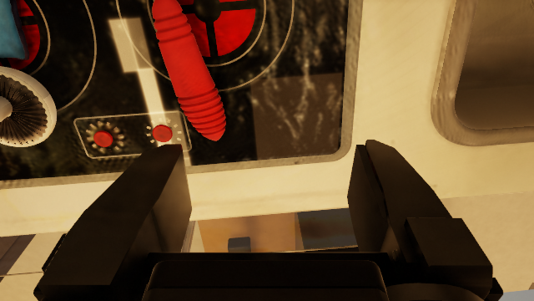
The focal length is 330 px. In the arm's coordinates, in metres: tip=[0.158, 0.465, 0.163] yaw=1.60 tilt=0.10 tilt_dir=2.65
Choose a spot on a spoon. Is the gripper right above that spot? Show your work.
Spoon: pixel (178, 53)
Spot straight below the gripper: (258, 75)
Gap right in the picture ≈ -0.040 m
Gap up in the picture ≈ 0.018 m
Picture right, in the arm's axes = (cos(yaw), sin(yaw)) = (cos(1.60), sin(1.60)) = (-0.029, 1.000)
Picture up, in the arm's axes = (-sin(yaw), cos(yaw)) = (-1.000, -0.029)
Move = gap right · picture right + gap up · picture up = -0.040 · (-0.029, 1.000) + 0.018 · (-1.000, -0.029) = (-0.017, -0.041) m
Target = tip + move = (0.158, 0.465) + (-0.017, -0.041) = (0.141, 0.424) m
Length of the move = √((-0.017)² + (-0.041)²) = 0.044 m
Lined up (within 0.02 m)? 0.044 ≥ 0.02, so no
